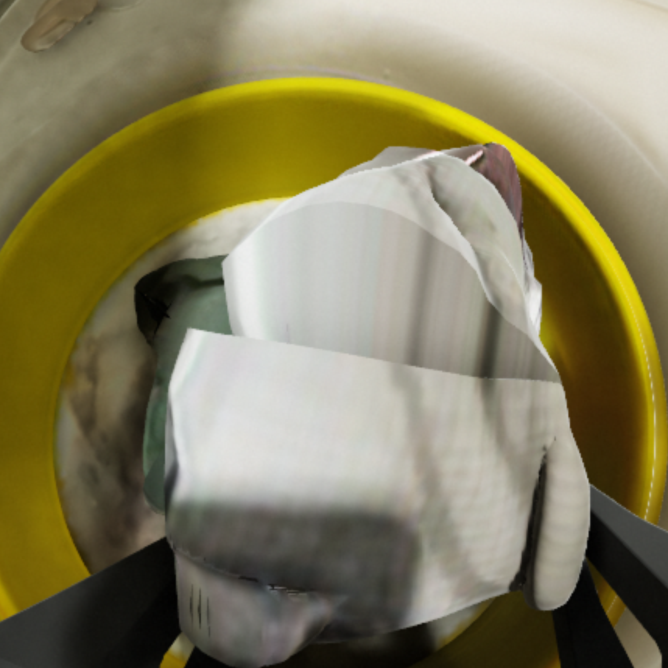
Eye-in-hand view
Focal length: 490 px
- How far away from the viewer does pixel (263, 327) sit?
- 9.9 cm
- Which is nearer in depth, pixel (337, 123) or pixel (527, 360)?
- pixel (527, 360)
- How much distance separates the camera from pixel (232, 285)?
- 9.6 cm
- Checking: how far is pixel (396, 242) from my camera right now?
- 8.3 cm
- What distance separates pixel (477, 636) from the camera?
- 20.0 cm
- depth from camera for pixel (643, 341)
- 17.7 cm
